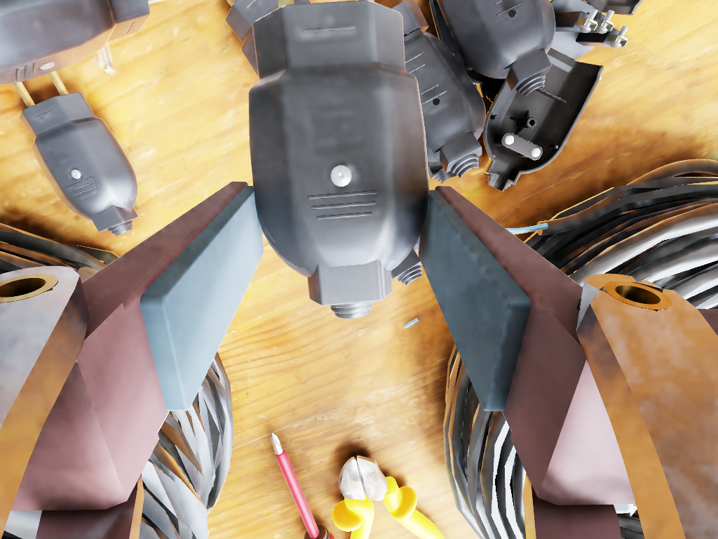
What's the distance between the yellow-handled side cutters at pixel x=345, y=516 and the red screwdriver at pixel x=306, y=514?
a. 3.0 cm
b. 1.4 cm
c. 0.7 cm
a
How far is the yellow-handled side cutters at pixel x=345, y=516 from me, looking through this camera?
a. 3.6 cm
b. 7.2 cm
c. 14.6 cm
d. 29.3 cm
d
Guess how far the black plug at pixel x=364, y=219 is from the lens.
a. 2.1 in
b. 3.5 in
b
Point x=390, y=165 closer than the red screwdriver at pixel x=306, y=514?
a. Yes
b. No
a
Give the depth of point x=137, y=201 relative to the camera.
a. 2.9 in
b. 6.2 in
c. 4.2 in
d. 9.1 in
d
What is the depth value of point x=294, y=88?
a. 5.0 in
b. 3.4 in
b
